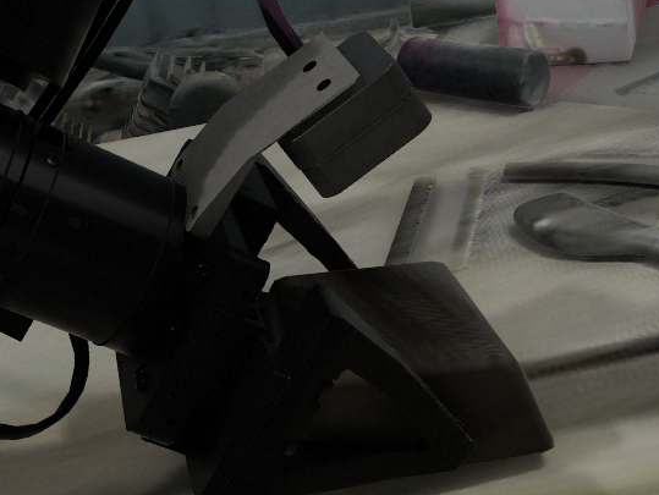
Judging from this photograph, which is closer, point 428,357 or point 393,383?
point 393,383

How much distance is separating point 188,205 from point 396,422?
95 millimetres

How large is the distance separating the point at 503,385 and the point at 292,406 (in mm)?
84

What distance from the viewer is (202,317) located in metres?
0.347

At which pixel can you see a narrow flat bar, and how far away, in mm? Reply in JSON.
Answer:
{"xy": [421, 191], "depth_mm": 616}

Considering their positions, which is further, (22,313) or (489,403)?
(489,403)

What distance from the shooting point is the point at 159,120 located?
1.530m

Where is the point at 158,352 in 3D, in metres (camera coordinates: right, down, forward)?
(-0.050, 0.031, 0.364)

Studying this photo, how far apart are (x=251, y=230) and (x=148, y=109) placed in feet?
3.866

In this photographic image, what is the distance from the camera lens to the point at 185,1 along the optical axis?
1.905m

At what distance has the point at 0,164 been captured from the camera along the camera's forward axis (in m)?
0.347

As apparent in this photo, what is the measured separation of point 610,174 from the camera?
1.974 ft

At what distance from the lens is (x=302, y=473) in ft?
1.185

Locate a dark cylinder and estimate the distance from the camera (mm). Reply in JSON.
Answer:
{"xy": [467, 76], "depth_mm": 716}

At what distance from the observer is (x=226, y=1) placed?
1.909 m

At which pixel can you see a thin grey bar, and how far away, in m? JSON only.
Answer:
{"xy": [593, 169], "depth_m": 0.607}

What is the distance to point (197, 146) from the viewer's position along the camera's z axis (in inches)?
15.66

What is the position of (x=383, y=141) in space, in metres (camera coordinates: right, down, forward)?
(0.016, -0.031, 0.361)

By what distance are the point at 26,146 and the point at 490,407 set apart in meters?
0.166

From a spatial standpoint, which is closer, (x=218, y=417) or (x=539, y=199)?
(x=218, y=417)
